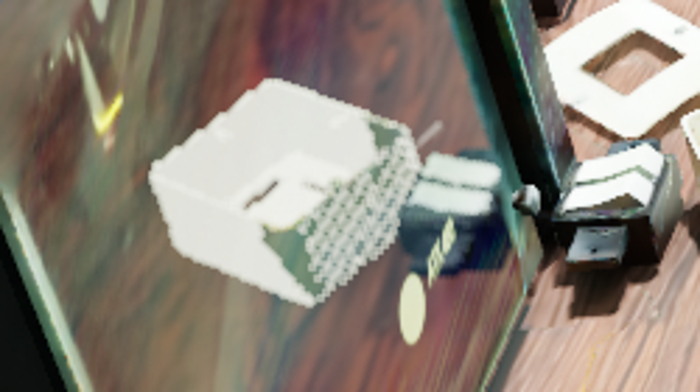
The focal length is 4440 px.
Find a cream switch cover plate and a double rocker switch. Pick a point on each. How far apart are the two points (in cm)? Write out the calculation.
Cream switch cover plate: at (589, 93), depth: about 167.8 cm
Double rocker switch: at (617, 205), depth: about 158.3 cm
Offset in the image plane: about 4.7 cm
Depth offset = 167.8 - 158.3 = 9.5 cm
Straight-line distance = sqrt(offset in the image plane^2 + depth offset^2) = sqrt(4.7^2 + 9.5^2) = 10.6 cm
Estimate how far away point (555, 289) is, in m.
1.597
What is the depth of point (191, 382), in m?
1.328
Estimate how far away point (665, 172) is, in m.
1.595
